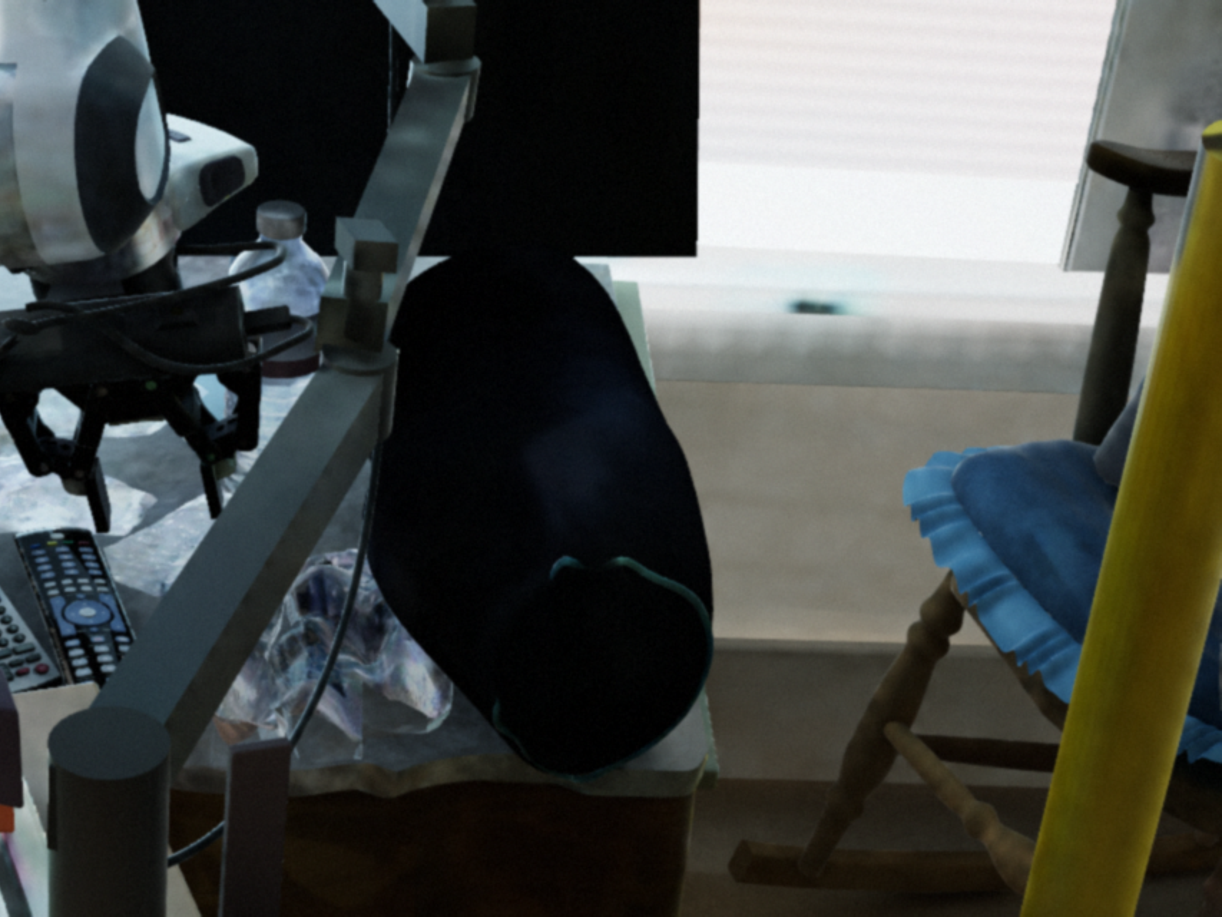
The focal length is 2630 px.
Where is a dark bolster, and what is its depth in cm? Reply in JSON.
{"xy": [536, 367], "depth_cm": 151.3}
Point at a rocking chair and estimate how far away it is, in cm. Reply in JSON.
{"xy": [782, 863], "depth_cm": 218.8}
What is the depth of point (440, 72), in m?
1.057
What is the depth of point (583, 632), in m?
1.365
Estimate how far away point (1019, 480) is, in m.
1.922
